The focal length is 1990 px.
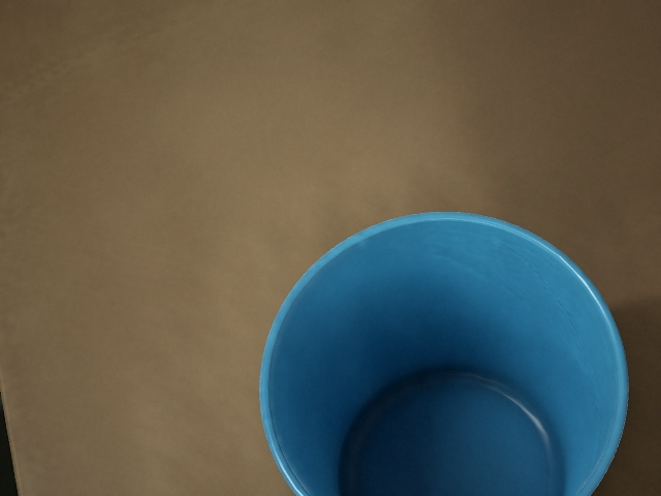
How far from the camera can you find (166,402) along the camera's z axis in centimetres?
50.7

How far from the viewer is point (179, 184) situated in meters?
0.527

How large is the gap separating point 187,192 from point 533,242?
133mm

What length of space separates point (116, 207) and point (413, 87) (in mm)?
85

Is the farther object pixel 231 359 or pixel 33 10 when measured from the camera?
pixel 33 10

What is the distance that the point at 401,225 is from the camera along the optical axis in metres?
0.426

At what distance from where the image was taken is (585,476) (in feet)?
1.424

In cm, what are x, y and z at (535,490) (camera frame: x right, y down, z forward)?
(5.0, 5.9, 48.6)

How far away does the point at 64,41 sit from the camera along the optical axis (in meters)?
0.545

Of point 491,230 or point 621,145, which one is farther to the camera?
point 621,145

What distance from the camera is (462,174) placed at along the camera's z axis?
1.710 ft

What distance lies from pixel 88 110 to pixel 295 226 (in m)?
0.067

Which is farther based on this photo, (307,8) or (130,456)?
(307,8)

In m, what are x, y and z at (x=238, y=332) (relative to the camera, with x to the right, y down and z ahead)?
(-0.024, 0.022, 0.511)

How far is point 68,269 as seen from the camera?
52.2 cm

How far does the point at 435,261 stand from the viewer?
44.4cm

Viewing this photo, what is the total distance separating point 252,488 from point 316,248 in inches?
2.57

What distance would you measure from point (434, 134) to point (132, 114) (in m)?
0.082

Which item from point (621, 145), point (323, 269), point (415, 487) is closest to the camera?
point (323, 269)

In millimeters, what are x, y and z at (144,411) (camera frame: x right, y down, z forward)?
(-48, 42, 506)

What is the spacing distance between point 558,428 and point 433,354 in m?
0.035

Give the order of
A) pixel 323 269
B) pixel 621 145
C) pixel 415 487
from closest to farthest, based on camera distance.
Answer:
1. pixel 323 269
2. pixel 415 487
3. pixel 621 145

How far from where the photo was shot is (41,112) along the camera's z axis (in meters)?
0.538
